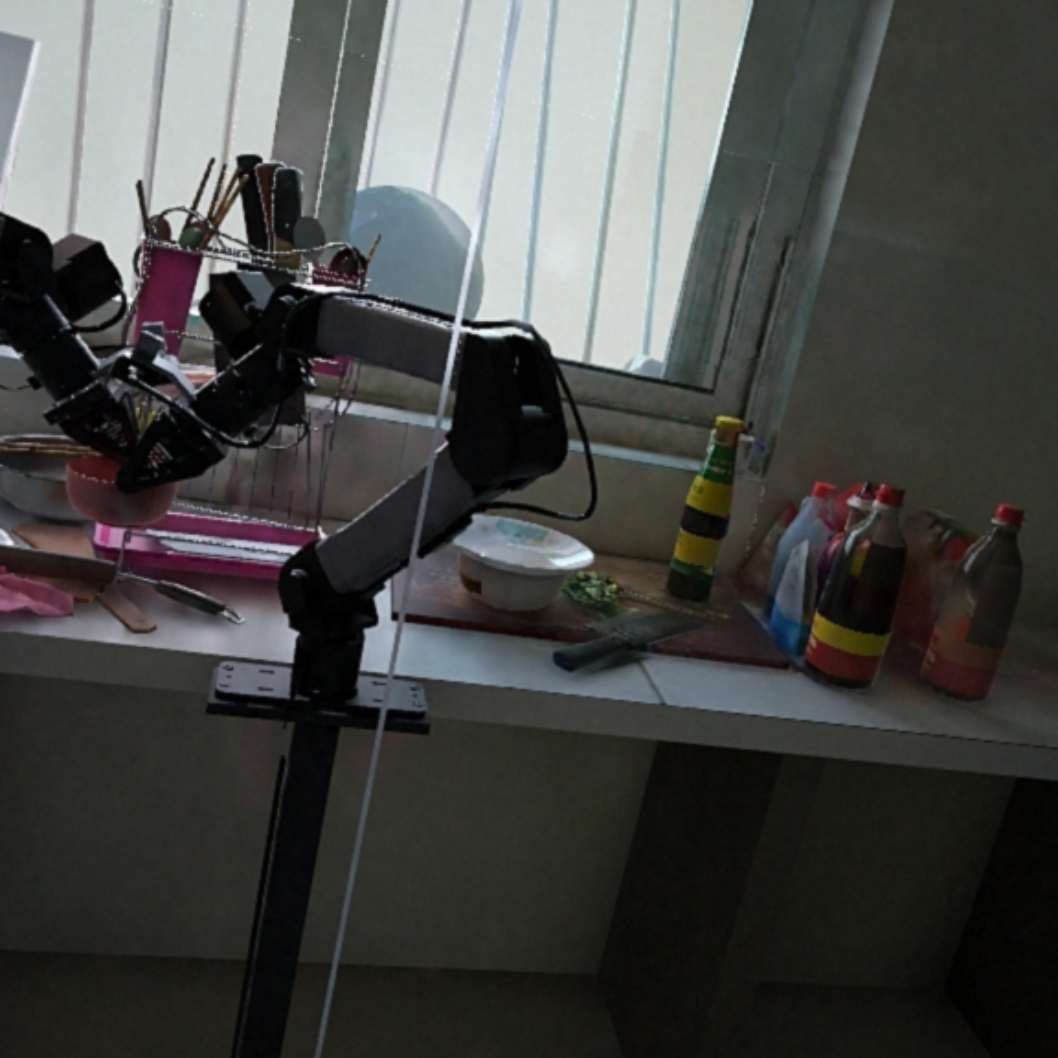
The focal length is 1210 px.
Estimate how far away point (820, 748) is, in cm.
146.1
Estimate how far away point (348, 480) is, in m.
1.753
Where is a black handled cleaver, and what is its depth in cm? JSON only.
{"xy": [572, 660], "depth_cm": 140.9}
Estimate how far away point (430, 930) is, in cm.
202.0
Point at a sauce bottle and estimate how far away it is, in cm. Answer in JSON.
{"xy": [979, 594], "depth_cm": 160.0}
